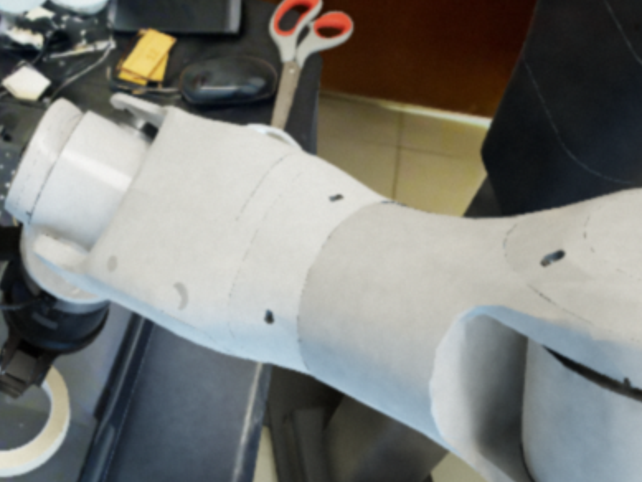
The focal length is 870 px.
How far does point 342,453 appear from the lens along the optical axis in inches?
52.94

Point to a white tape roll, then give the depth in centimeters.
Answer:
(27, 454), 65.1 centimeters

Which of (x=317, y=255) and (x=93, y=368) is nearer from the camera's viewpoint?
(x=317, y=255)

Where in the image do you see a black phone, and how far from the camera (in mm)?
(215, 10), 1033 mm

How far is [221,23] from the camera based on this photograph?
3.354 feet

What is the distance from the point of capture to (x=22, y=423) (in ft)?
2.242

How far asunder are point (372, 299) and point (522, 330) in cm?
5.6

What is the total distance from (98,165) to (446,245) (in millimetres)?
215

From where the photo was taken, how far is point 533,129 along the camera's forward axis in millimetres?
761

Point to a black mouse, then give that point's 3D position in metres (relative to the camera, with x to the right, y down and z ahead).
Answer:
(236, 78), at (-0.093, -0.175, 0.946)

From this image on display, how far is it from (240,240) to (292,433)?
1.139 m

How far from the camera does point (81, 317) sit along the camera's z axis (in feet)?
1.845

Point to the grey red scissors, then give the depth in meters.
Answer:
(316,0), 1.069 meters

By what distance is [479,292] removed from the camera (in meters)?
0.305

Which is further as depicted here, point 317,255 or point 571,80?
point 571,80

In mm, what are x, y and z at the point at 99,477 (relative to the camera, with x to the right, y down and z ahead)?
(-179, 193, 689)

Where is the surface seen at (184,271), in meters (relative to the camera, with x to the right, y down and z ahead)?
(-0.061, 0.014, 0.385)

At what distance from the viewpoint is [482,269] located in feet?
1.016

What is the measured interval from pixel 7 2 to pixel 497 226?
0.799 metres

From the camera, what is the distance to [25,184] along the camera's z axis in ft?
1.492

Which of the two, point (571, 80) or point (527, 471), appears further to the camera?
point (571, 80)
